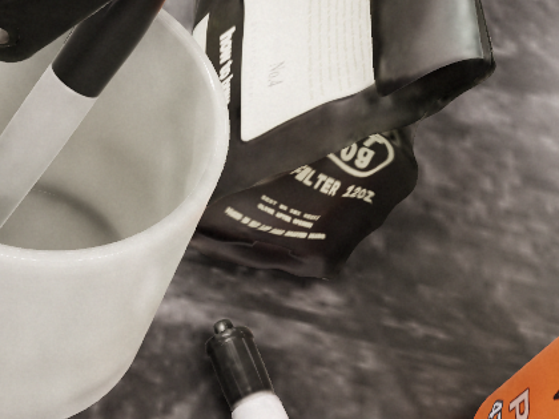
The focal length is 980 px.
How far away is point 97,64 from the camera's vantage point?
0.726ft

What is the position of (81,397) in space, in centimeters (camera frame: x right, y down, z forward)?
(-5.2, 5.0, 25.8)

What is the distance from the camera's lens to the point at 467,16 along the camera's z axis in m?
0.280

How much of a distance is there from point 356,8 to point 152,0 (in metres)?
0.127

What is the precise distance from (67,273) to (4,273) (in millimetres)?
12

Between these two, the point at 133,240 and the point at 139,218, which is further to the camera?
the point at 139,218

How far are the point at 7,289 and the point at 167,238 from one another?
0.034 m

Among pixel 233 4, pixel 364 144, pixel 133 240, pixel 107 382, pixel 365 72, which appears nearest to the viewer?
pixel 133 240

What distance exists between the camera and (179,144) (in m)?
0.243

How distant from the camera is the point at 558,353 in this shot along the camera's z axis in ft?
0.982

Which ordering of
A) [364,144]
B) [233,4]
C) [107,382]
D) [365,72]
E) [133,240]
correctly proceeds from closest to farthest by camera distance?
[133,240], [107,382], [365,72], [364,144], [233,4]

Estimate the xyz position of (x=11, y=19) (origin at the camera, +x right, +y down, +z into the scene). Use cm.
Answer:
(-4.8, -3.4, 17.1)

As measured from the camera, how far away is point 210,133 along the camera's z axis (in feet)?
0.719

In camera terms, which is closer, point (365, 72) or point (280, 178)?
point (365, 72)

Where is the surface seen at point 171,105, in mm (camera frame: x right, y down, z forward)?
(-27, -26, 242)

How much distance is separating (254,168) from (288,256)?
0.171 feet

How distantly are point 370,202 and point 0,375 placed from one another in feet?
0.519

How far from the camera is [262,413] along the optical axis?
0.318 metres

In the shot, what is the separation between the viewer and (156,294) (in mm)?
231

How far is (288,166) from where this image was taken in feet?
1.041

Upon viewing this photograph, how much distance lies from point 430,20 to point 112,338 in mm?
129

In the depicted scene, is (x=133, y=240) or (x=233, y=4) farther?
(x=233, y=4)

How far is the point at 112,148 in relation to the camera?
0.890ft
